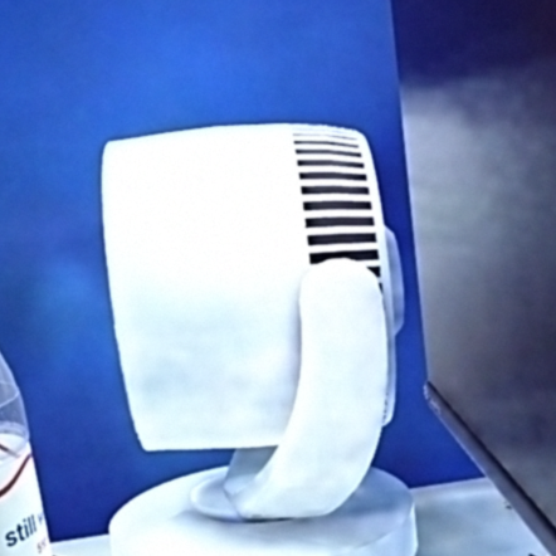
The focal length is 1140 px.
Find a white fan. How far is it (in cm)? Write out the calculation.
Pixel: (224, 263)
Opposite edges: (124, 382), (396, 367)
Size in the image = √((396 - 124)² + (382 - 367)²) = 272 px
Actual size ≈ 15.3 cm
Distance from the camera = focal length × actual size / size in the image = 1140 × 15.3 / 272 = 64.1 cm
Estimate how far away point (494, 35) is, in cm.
31.6
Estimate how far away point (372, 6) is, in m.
0.805
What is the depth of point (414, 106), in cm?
43.1
